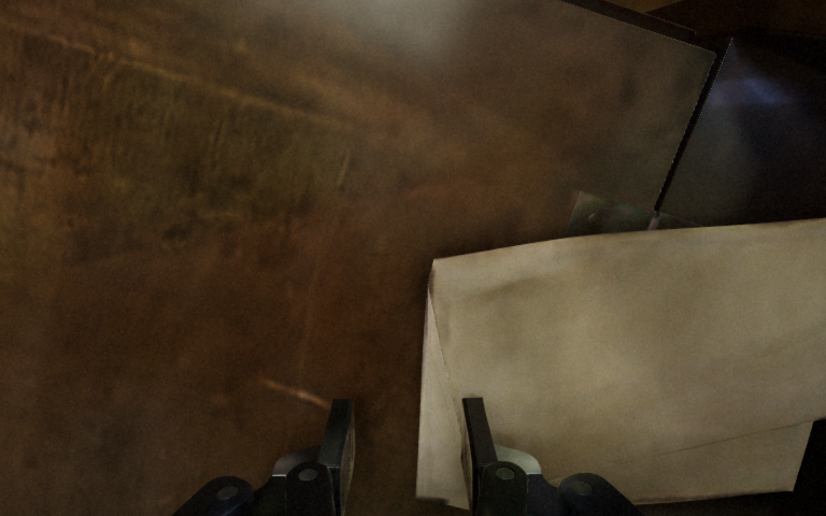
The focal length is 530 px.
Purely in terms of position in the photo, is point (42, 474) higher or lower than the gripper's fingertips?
Lower

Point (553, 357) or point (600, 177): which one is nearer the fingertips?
Point (553, 357)

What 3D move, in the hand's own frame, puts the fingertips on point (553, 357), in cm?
5.4 cm right, then 1.5 cm up, then 1.7 cm forward

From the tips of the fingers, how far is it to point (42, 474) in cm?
About 15.5 cm

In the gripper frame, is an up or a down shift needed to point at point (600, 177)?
Up

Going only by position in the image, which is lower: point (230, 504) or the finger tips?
Point (230, 504)

